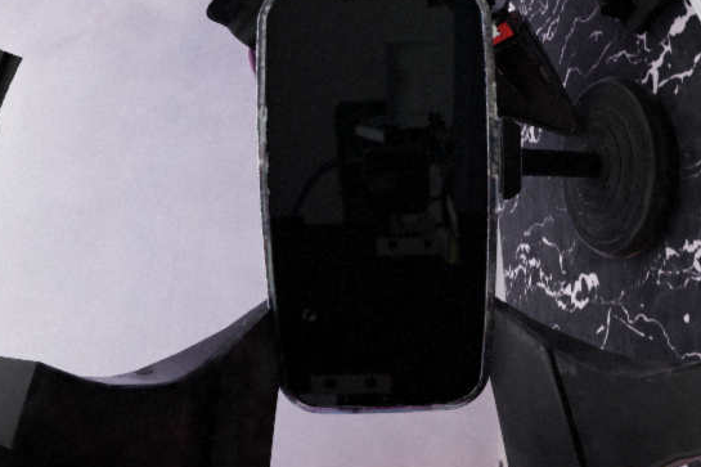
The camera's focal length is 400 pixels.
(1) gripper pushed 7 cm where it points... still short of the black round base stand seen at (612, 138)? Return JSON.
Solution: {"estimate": true}
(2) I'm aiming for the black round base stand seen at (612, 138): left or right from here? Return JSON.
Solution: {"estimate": "right"}
